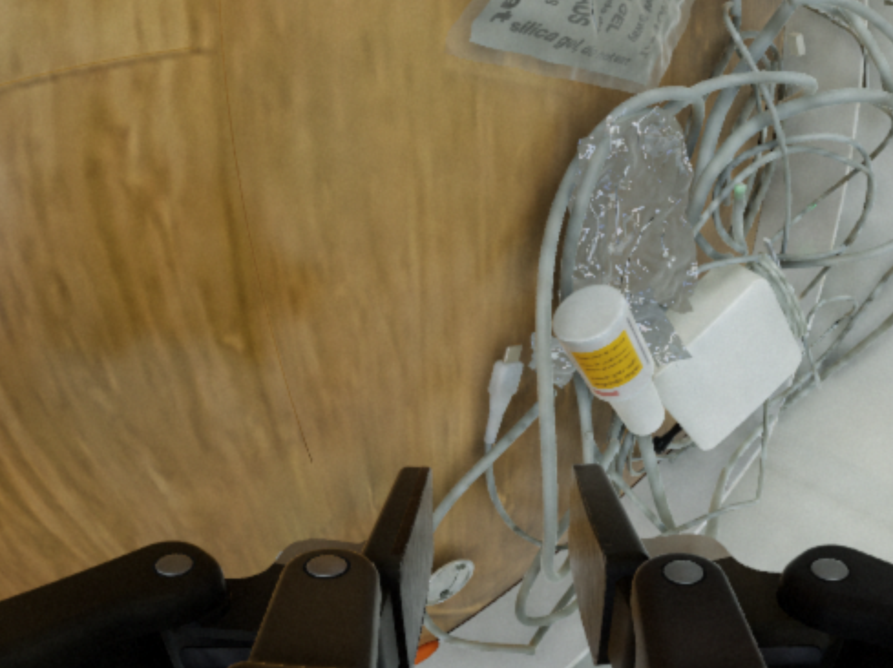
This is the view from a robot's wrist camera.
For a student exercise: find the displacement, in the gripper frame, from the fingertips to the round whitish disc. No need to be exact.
Left 0.02 m, down 0.09 m, forward 0.09 m.
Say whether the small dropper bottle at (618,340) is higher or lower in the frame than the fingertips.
Higher.
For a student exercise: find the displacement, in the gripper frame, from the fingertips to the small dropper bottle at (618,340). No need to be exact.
Right 0.04 m, up 0.03 m, forward 0.06 m.
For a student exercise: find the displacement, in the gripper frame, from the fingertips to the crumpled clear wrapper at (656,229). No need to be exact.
Right 0.05 m, up 0.06 m, forward 0.07 m.
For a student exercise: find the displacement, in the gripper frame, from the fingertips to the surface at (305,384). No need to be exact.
Left 0.05 m, up 0.02 m, forward 0.02 m.
